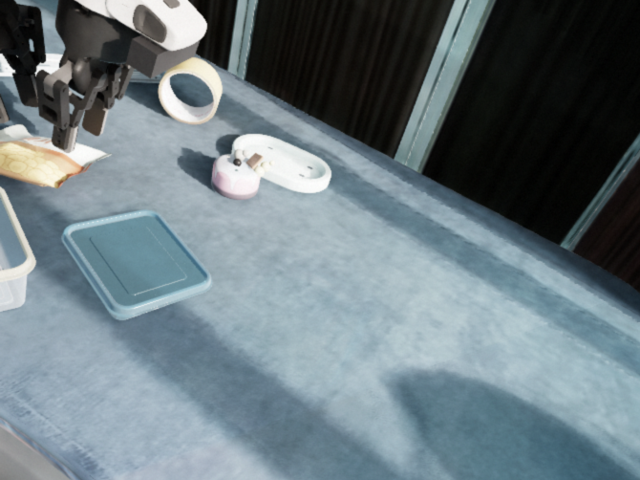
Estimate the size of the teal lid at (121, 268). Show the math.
Physical size ≈ 11.4 cm
Opposite edges: (92, 288), (175, 233)
Apparent size = √((175 − 92)² + (288 − 233)²) = 100 px
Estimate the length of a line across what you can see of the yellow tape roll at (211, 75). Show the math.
Physical size ≈ 10.2 cm
Opposite edges: (176, 119), (205, 61)
Apparent size = √((205 − 176)² + (119 − 61)²) = 65 px
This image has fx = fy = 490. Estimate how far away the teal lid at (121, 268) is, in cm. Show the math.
Distance from the camera = focal length × physical size / apparent size = 490 × 11.4 / 100 = 55.9 cm
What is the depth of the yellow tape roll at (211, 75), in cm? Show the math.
Distance from the camera = focal length × physical size / apparent size = 490 × 10.2 / 65 = 76.9 cm
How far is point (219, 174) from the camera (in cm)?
66.4
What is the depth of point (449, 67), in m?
0.893
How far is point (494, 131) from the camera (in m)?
1.001
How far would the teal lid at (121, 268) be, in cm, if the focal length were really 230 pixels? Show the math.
Distance from the camera = focal length × physical size / apparent size = 230 × 11.4 / 100 = 26.2 cm
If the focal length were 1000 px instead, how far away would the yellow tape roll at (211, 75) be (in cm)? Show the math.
Distance from the camera = focal length × physical size / apparent size = 1000 × 10.2 / 65 = 156.9 cm
